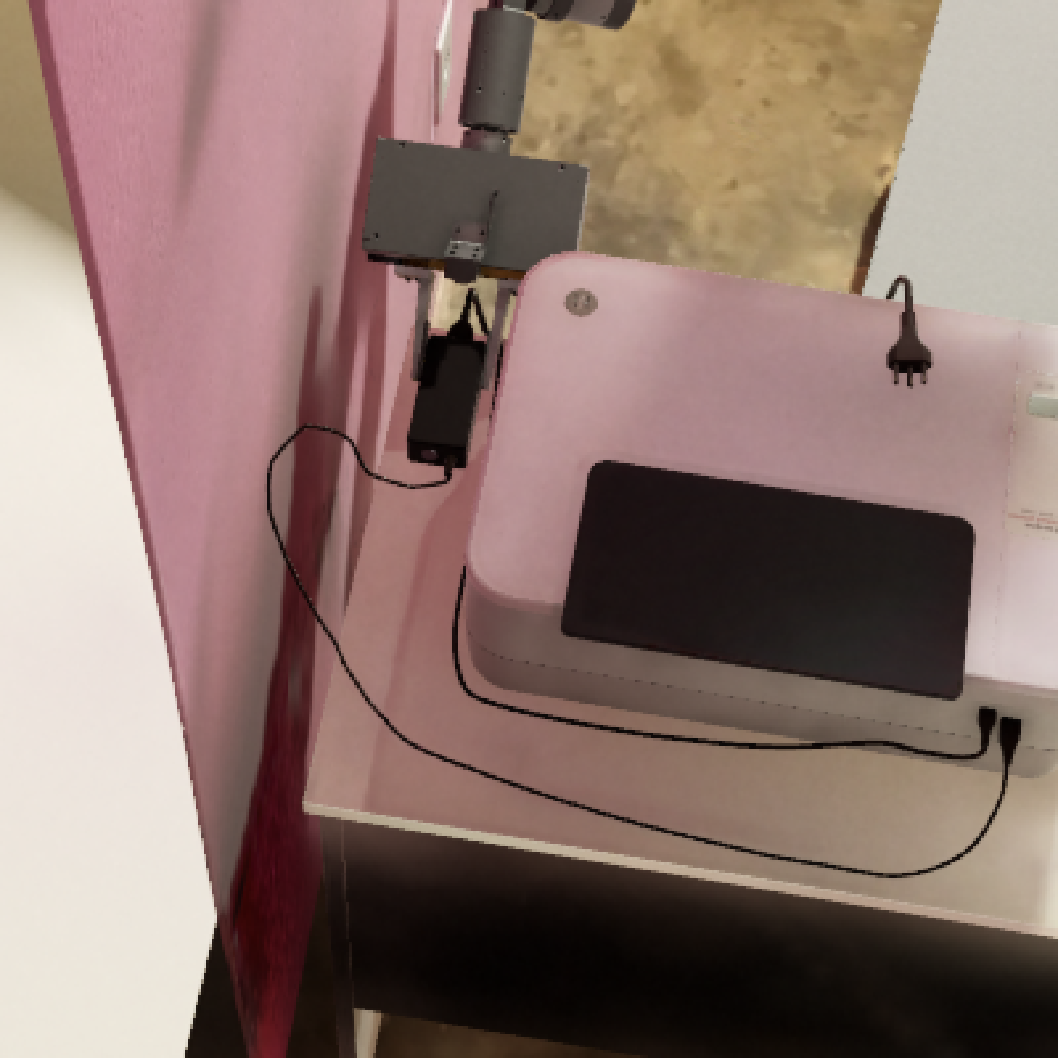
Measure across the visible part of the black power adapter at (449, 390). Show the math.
Physical size ≈ 4.7 cm
Opposite edges: (418, 384), (481, 397)
Size in pixels = √((481 − 418)² + (397 − 384)²) = 64 px
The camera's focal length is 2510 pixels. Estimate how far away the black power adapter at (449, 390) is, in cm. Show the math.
Depth = focal length × physical size ÷ size in pixels = 2510 × 4.7 ÷ 64 = 184.3 cm
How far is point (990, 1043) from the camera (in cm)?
189.9
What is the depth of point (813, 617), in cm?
161.4
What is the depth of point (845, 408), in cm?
170.2
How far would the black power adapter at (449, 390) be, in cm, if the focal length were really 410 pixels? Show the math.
Depth = focal length × physical size ÷ size in pixels = 410 × 4.7 ÷ 64 = 30.1 cm
